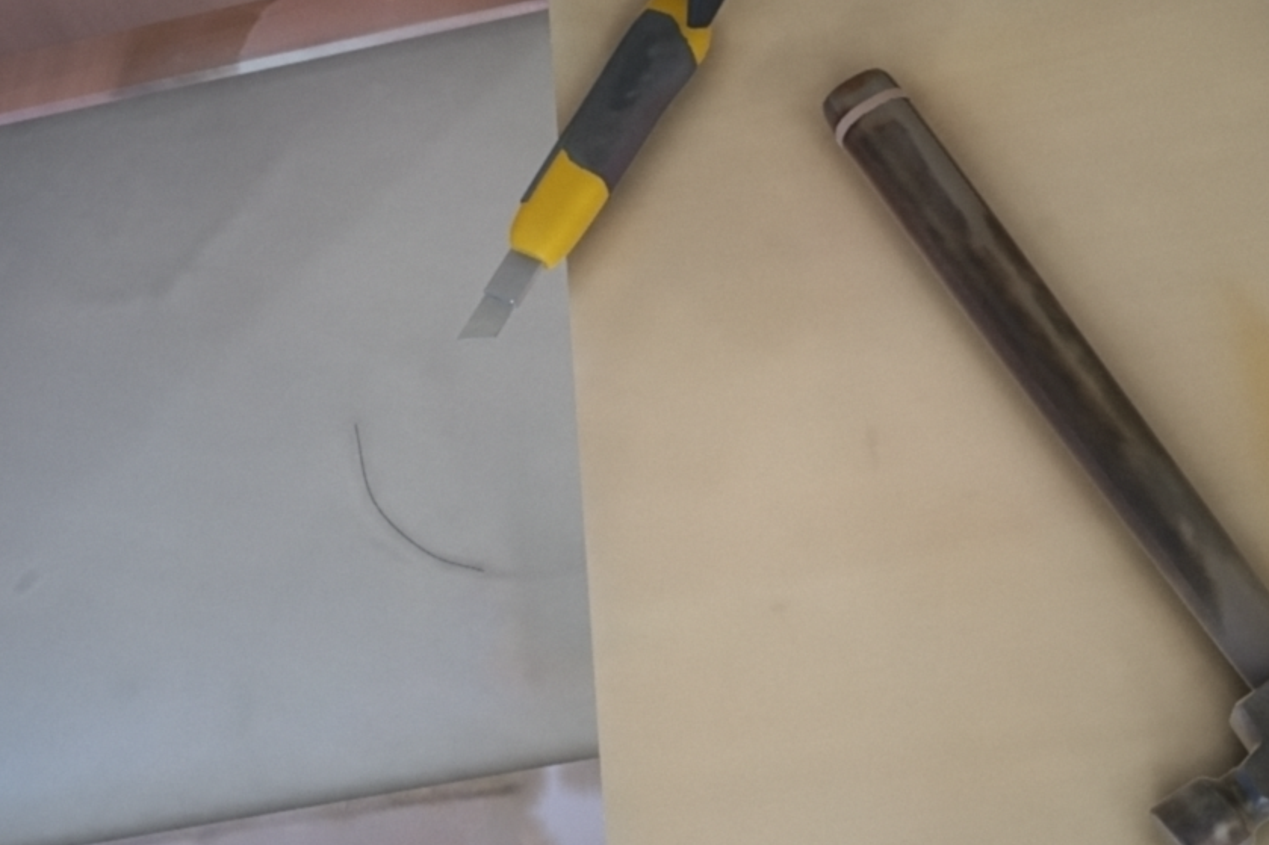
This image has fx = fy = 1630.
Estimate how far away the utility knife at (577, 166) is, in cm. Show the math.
Real span ≈ 3.0 cm
Opposite edges: (552, 149), (613, 191)
Span in pixels = √((613 − 552)² + (191 − 149)²) = 74 px
Distance = focal length × real span / span in pixels = 1630 × 3.0 / 74 = 66.1 cm
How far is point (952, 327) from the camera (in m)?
0.603
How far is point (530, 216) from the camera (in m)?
0.640
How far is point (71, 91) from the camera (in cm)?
182.8
